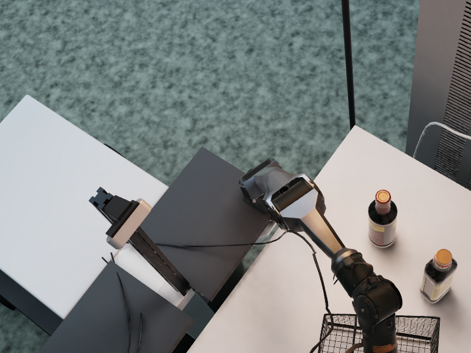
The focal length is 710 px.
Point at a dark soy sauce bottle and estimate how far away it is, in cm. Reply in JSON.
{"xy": [384, 217], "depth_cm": 149.7}
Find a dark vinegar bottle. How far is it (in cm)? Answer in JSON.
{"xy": [437, 283], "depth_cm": 143.1}
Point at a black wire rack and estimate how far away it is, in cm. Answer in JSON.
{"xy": [433, 337], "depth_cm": 141.8}
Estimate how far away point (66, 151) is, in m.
1.858
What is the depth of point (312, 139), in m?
2.639
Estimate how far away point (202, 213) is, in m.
1.705
